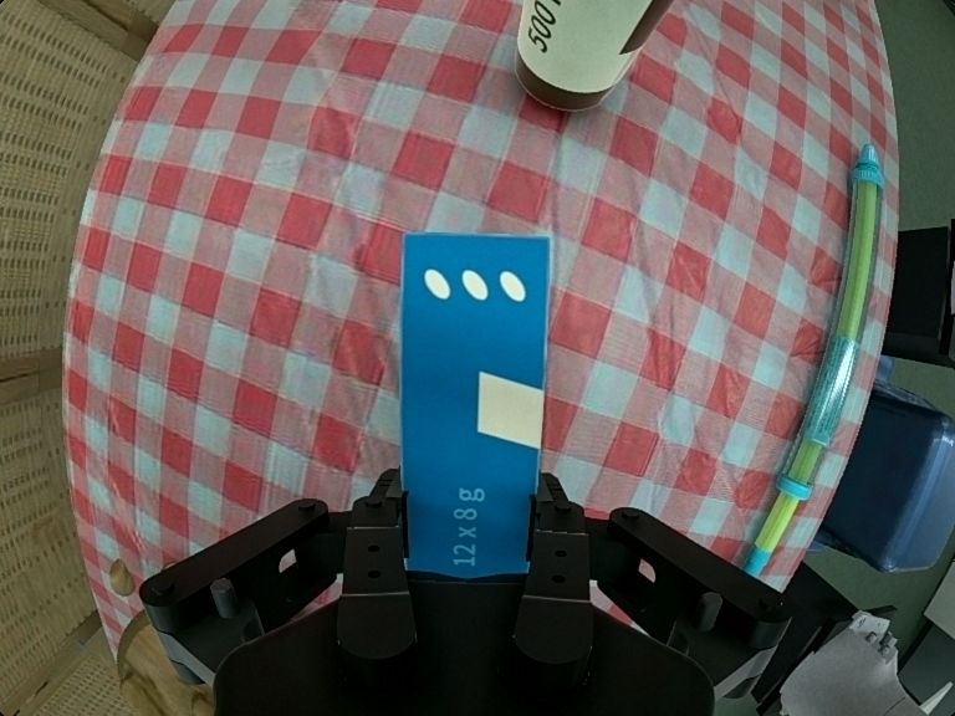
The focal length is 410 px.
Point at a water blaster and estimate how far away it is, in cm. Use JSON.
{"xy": [812, 428], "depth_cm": 22.7}
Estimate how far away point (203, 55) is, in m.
0.208
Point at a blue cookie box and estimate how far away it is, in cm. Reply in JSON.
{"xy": [493, 446], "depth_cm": 11.7}
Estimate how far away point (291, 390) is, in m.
0.243
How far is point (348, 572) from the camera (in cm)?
6.8
